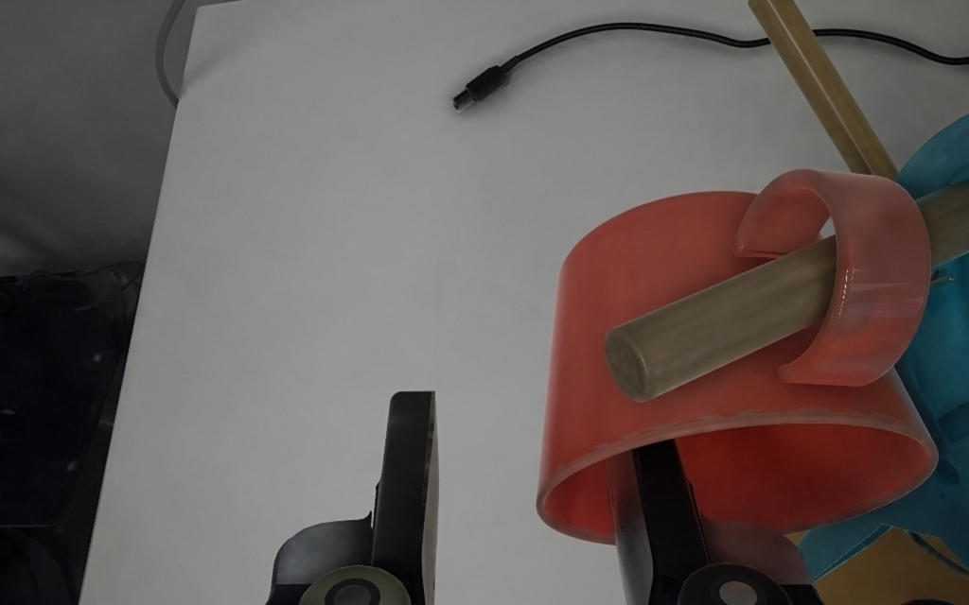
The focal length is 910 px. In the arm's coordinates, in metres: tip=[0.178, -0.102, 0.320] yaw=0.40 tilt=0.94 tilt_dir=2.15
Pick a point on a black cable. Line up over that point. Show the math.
Black cable: at (479, 91)
Spot straight below the gripper: below the picture
Error right in the picture: about -0.079 m
Error up in the picture: about 0.284 m
Picture right, in the arm's axes = (cos(yaw), sin(yaw)) = (cos(0.40), sin(0.40)) = (0.921, 0.389)
Picture up, in the arm's axes = (-sin(yaw), cos(yaw)) = (-0.389, 0.921)
Move = error right * picture right + error up * picture up = -0.079 * (0.921, 0.389) + 0.284 * (-0.389, 0.921) = (-0.183, 0.231) m
Goal = tip + move = (0.178, -0.102) + (-0.183, 0.231) = (-0.005, 0.129) m
Length of the move = sqrt((-0.183)^2 + 0.231^2) = 0.295 m
Lined up already (within 0.02 m)? 0.295 >= 0.02, so no
